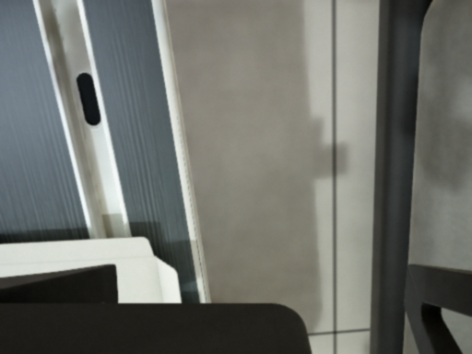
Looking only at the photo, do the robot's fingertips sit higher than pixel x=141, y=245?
no

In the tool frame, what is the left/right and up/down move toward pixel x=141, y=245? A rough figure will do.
left 6 cm / down 3 cm

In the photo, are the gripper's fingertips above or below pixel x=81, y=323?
above

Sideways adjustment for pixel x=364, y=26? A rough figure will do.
right 11 cm

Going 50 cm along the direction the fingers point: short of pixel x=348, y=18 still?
no

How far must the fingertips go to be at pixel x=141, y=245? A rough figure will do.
12 cm

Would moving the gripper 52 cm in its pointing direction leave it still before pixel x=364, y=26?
no

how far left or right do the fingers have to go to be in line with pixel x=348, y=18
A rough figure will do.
right 10 cm

